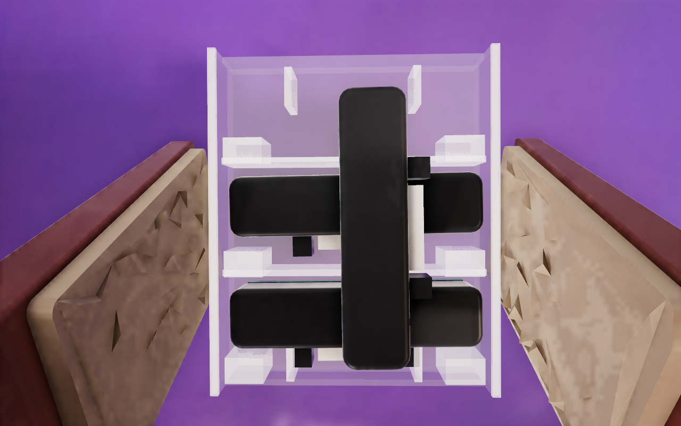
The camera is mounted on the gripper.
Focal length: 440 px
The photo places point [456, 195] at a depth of three inches.
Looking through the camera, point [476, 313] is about three inches away.
